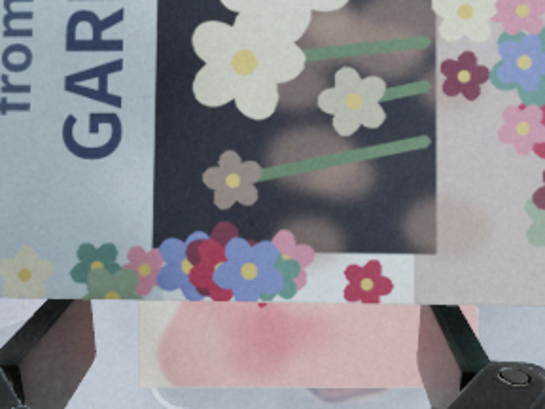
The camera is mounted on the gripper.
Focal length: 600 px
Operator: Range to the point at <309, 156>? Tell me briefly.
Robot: The point at <309, 156> sits 12.0cm from the camera.
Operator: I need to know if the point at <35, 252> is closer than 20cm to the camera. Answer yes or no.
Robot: yes
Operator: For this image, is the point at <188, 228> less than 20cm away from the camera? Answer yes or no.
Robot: yes
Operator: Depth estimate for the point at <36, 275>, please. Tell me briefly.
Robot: The point at <36, 275> lies at roughly 12.2cm from the camera.
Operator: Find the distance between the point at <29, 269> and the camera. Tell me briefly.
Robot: The distance between the lens and the point at <29, 269> is 12.3cm.
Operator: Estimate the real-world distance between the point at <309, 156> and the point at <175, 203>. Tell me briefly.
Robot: Measured in 3D, the distance from the point at <309, 156> to the point at <175, 203> is 2.9cm.
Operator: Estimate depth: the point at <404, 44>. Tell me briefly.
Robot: The point at <404, 44> is at a depth of 12.0cm.
